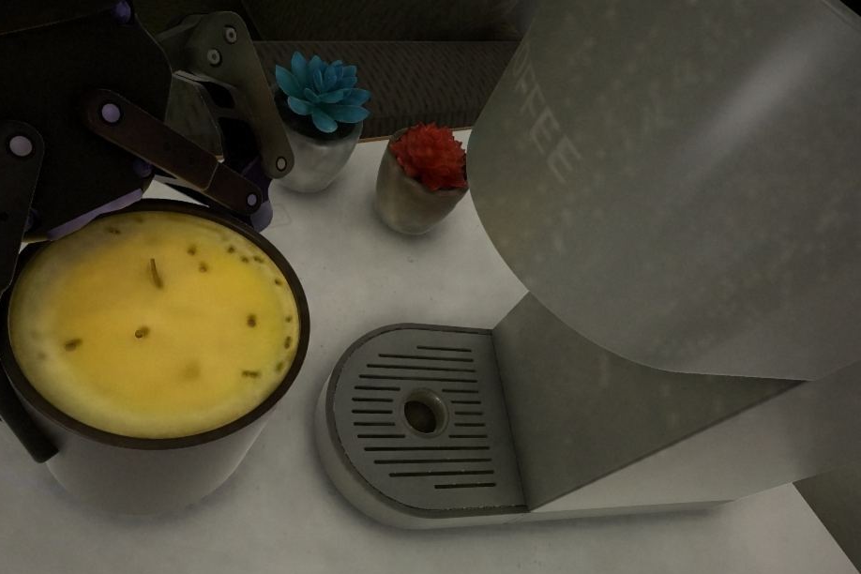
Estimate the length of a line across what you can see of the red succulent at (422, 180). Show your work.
Actual size ≈ 7.4 cm
Endpoints: (422, 123), (422, 233)
Apparent size = 233 - 123 = 110 px
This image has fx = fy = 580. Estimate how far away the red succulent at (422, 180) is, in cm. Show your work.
Depth = focal length · actual size / apparent size = 580 · 7.4 / 110 = 39.0 cm
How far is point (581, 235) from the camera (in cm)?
12.8
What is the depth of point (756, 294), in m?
0.122
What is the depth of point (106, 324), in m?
0.178
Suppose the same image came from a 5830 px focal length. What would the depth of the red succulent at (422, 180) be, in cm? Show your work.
Depth = focal length · actual size / apparent size = 5830 · 7.4 / 110 = 392.2 cm
